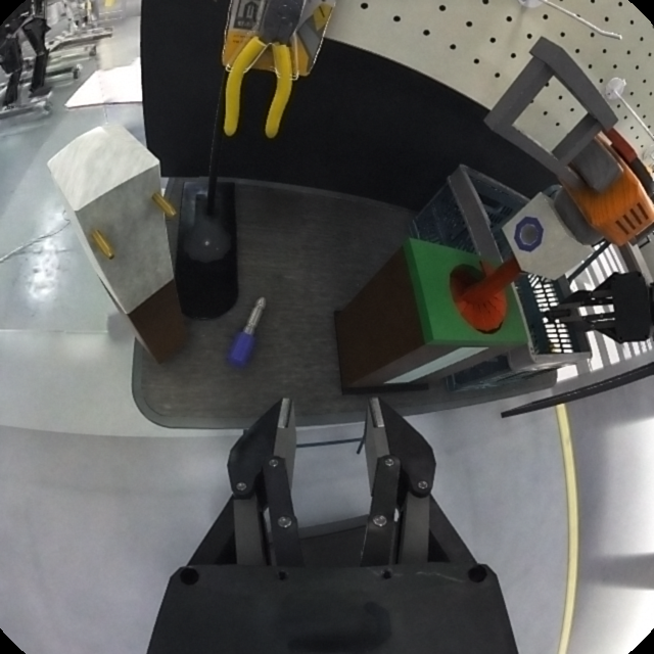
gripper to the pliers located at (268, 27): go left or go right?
Left
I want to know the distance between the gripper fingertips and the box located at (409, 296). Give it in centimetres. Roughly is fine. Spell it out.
Thirteen centimetres
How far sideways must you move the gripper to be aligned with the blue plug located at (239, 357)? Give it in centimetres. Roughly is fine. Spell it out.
Left: nine centimetres
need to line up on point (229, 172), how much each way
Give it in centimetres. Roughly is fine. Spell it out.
Left: fifteen centimetres; up: fifteen centimetres
